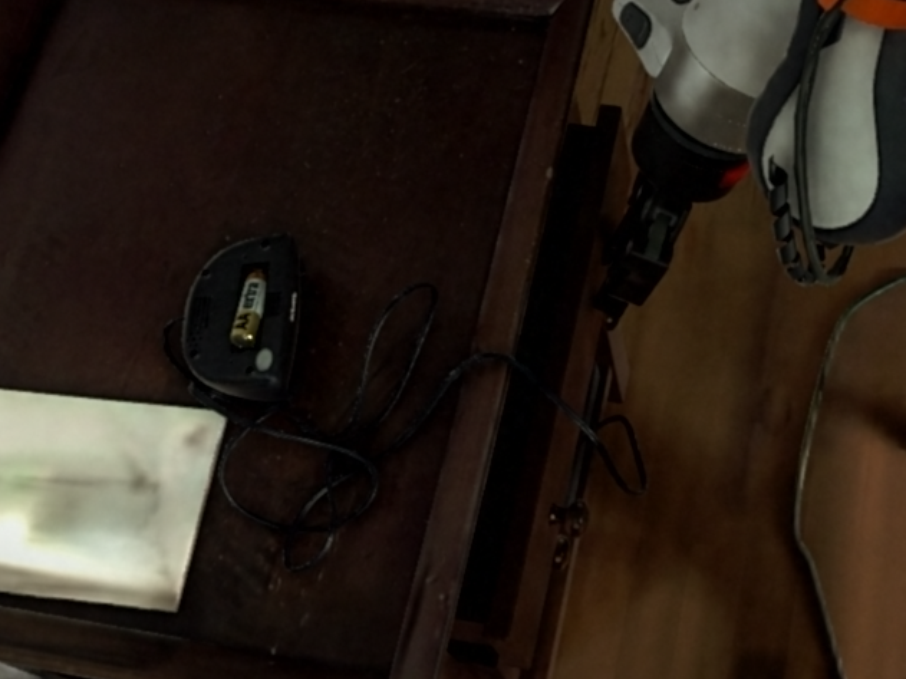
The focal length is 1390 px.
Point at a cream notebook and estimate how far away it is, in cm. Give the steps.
Location: (127, 498)
Edges: (47, 596), (69, 396)
Apparent size = sqrt((69 - 47)^2 + (596 - 396)^2) = 201 px
Actual size ≈ 12.2 cm
Depth = focal length * actual size / apparent size = 1390 * 12.2 / 201 = 84.4 cm
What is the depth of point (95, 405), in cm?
84.9
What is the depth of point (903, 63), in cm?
63.9
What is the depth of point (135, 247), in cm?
90.4
